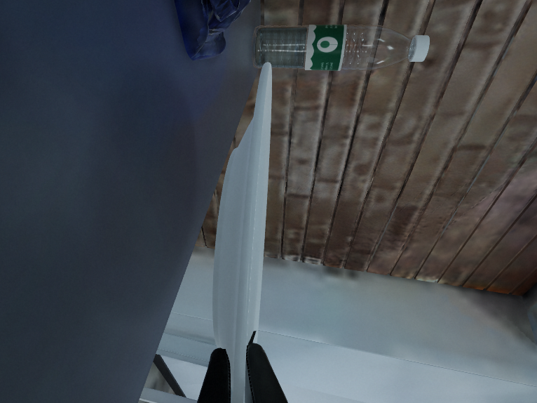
Prompt: What's the sideways correction so the jaws line up with the clear water bottle at x=329, y=47? Measure in cm. Tell me briefly.
Response: Something like 13.9 cm right.

Prompt: How far forward, along the gripper's axis, is the clear water bottle at x=329, y=47 from the tips of the jaws? Measure in cm. Tell me briefly.
Response: 41.9 cm in the pointing direction.

